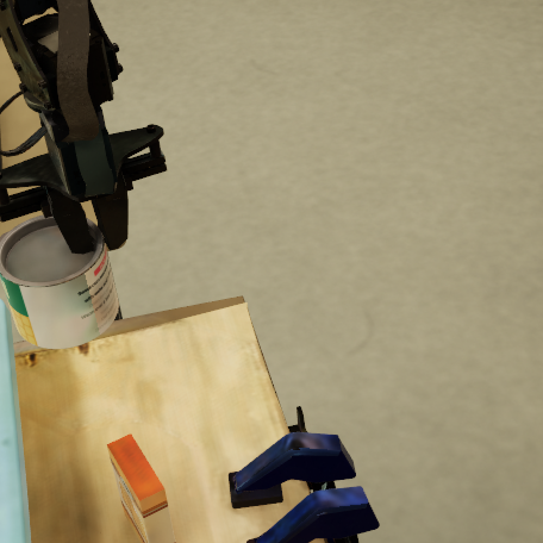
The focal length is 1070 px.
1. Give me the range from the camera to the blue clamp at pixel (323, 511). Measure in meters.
0.622 metres
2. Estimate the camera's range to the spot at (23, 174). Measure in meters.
0.585 metres
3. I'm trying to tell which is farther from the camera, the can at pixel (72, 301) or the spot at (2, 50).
The spot at (2, 50)
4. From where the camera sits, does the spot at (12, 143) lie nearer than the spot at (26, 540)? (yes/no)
No
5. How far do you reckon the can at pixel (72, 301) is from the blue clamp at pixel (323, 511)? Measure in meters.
0.190 metres
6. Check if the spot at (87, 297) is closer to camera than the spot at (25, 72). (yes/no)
No
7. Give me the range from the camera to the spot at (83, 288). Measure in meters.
0.617 metres
